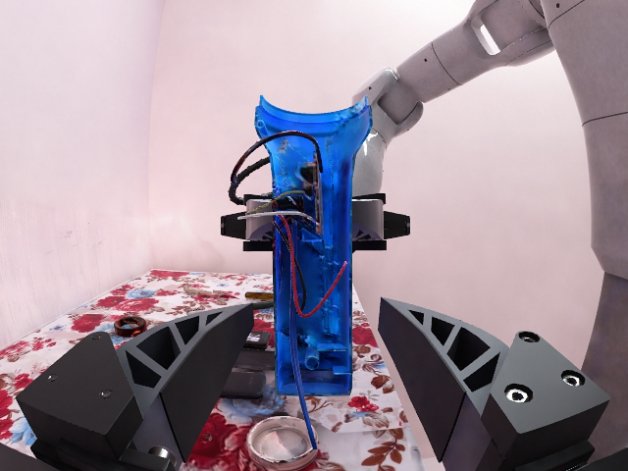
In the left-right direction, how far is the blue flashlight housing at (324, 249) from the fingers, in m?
Right: 0.005 metres.

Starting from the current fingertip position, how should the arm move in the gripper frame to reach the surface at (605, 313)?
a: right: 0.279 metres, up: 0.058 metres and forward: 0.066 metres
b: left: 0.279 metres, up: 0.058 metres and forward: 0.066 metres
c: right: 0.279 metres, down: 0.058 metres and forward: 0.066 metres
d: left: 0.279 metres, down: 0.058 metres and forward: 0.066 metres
c

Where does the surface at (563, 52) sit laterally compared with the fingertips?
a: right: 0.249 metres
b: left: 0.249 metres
a

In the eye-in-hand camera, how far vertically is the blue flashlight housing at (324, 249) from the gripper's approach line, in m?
Up: 0.016 metres.

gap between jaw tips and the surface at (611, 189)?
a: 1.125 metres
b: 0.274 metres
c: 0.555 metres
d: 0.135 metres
b

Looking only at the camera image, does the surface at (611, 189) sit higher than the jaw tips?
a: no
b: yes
b

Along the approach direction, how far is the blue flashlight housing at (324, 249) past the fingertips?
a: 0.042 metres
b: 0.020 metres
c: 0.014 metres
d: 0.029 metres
a

